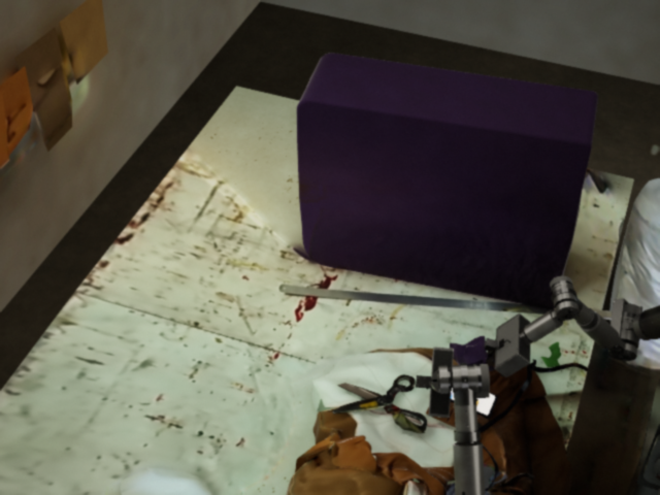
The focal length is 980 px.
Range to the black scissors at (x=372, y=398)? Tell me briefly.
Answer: Maybe 2.69 m.
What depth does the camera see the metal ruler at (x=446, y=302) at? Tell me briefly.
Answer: 3.05 m, roughly.
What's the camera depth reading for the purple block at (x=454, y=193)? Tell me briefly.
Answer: Looks like 2.81 m.
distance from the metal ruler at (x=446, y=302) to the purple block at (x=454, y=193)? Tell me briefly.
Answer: They're about 0.41 m apart.
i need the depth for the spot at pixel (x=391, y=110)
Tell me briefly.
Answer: Close to 2.67 m.
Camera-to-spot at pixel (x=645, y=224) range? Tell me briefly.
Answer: It's roughly 3.85 m from the lens.
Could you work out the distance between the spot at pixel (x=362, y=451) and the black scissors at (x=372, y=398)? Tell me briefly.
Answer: Looks like 0.25 m.
